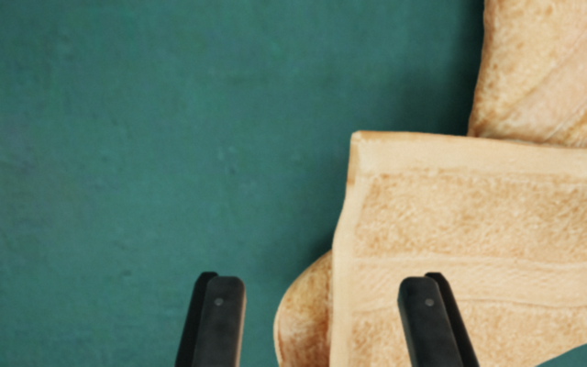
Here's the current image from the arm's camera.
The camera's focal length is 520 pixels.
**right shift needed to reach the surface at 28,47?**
no

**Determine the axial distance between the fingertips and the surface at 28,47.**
125mm

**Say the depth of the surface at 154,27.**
231mm

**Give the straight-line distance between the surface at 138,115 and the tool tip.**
147mm

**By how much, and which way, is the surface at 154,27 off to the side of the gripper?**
64mm to the left

